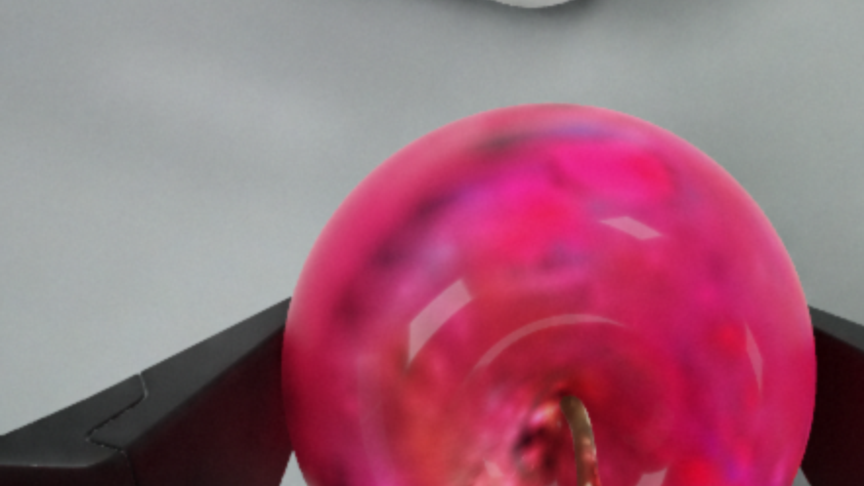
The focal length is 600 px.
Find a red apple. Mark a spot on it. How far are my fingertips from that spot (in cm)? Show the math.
Where the fingertips would meet: at (523, 321), depth ≈ 11.0 cm
Red apple: at (614, 445), depth ≈ 7.7 cm
Forward = object depth − fingertip depth = 7.7 − 11.0 = -3.3 cm
Right of the fingertips ≈ 1.1 cm
Down from the fingertips ≈ 1.3 cm
Total distance = √(forward² + right² + down²) = √((-3.3)² + 1.1² + 1.3²) = 3.7 cm
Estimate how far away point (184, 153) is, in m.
0.197
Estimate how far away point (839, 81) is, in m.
0.210
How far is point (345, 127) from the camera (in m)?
0.200
